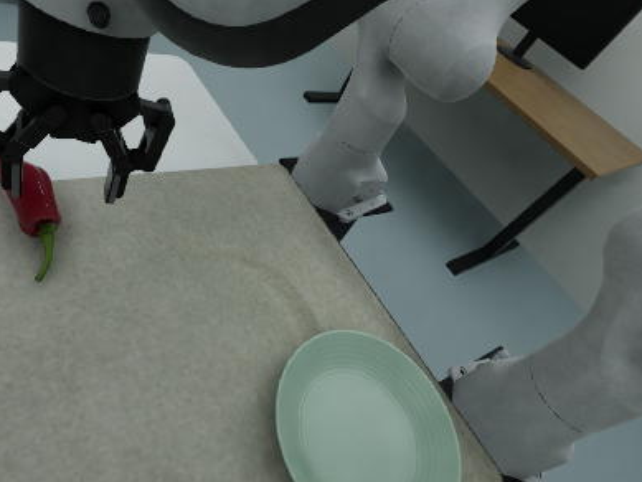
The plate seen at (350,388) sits 0.456 m from the camera.
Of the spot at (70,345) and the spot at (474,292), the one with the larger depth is the spot at (474,292).
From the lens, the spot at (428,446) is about 0.445 m away.
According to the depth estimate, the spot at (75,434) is 0.319 m from the camera.
